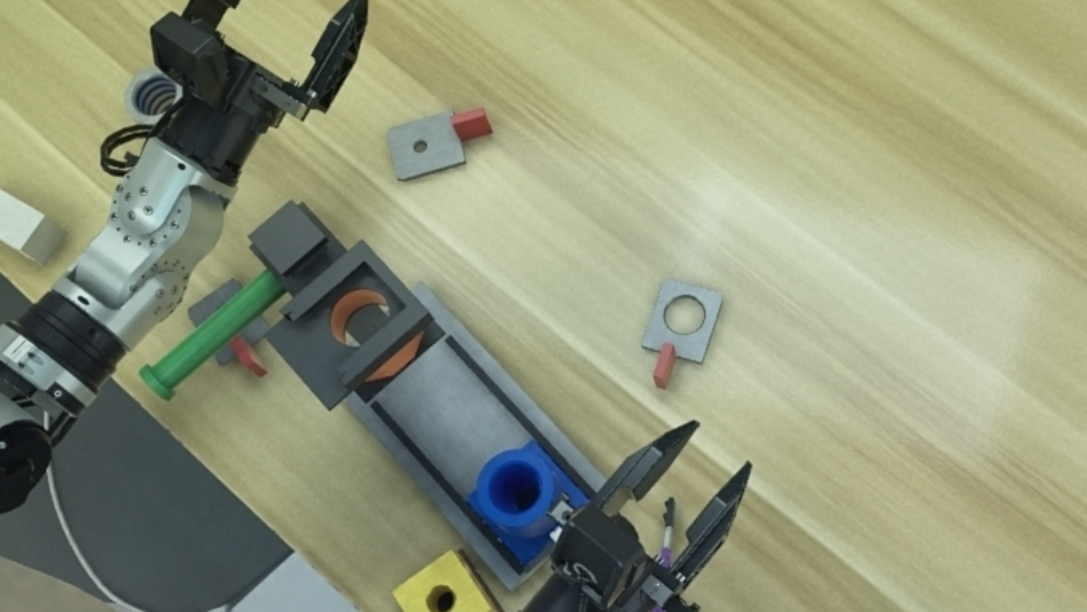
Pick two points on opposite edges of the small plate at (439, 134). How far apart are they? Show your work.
Actual size ≈ 7.7 cm
Opposite edges: (391, 156), (491, 127)
Size in pixels = sqrt((491 - 391)^2 + (156 - 127)^2) = 104 px
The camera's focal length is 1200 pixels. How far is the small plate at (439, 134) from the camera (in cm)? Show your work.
Depth = focal length * actual size / size in pixels = 1200 * 7.7 / 104 = 88.8 cm
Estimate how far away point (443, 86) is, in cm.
90.0
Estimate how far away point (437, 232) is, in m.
0.87
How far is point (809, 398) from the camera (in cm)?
81.2
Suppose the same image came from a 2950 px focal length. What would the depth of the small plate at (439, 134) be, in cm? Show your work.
Depth = focal length * actual size / size in pixels = 2950 * 7.7 / 104 = 218.4 cm
